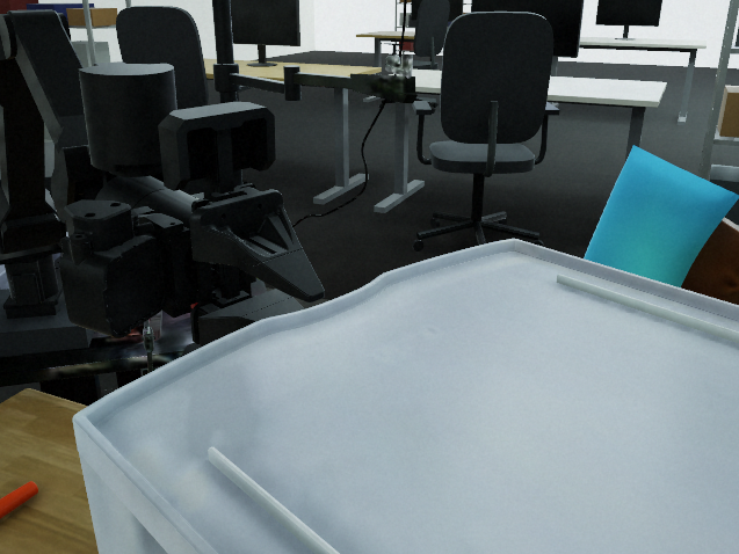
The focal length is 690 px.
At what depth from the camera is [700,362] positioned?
29.1cm

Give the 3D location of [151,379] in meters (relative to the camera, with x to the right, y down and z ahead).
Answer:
(-0.085, 0.040, 0.269)

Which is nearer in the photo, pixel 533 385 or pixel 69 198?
pixel 533 385

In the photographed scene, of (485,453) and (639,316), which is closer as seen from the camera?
(485,453)

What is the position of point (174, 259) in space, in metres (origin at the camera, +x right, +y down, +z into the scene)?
(-0.112, -0.010, 0.396)

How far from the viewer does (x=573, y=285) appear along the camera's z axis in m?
0.36

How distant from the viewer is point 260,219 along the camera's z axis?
1.284 ft

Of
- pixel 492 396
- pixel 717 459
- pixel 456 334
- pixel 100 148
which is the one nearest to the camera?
pixel 717 459

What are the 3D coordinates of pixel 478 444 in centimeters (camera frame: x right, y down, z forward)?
(3.8, 5.8, 24.0)

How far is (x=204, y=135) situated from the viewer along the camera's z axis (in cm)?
37.6

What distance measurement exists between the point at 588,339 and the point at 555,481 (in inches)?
4.08

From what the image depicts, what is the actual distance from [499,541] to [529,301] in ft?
0.55

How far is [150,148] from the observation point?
429 mm

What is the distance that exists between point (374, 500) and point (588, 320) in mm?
160

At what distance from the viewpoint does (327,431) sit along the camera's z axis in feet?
0.81

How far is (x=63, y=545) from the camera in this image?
0.60 meters

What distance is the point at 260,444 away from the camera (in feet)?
0.79

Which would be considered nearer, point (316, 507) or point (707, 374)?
point (316, 507)

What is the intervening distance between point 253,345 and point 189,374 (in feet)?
0.11

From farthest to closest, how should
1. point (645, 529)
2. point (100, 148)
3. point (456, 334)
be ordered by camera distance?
1. point (100, 148)
2. point (456, 334)
3. point (645, 529)

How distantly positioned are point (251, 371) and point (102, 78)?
226 mm

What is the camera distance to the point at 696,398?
26.6cm

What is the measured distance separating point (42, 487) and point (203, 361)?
47.9cm
